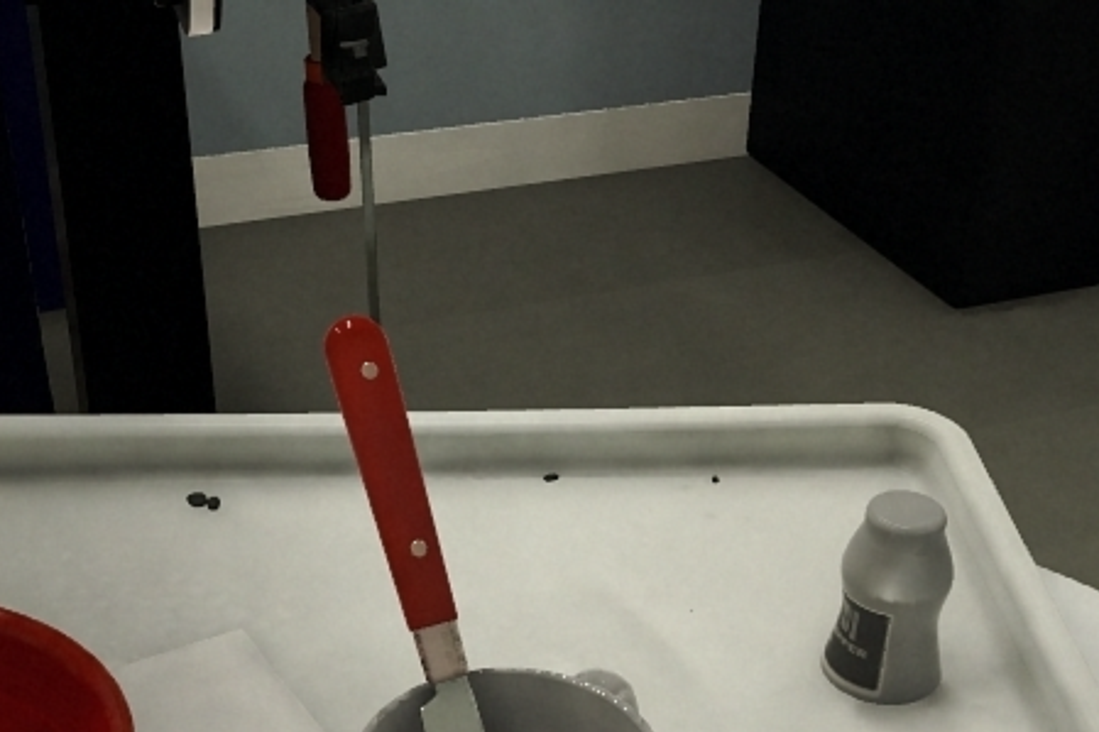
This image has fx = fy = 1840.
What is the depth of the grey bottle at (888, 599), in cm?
65.3
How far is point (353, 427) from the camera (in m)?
0.491
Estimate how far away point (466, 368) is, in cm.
237.5
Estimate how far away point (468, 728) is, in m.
0.496
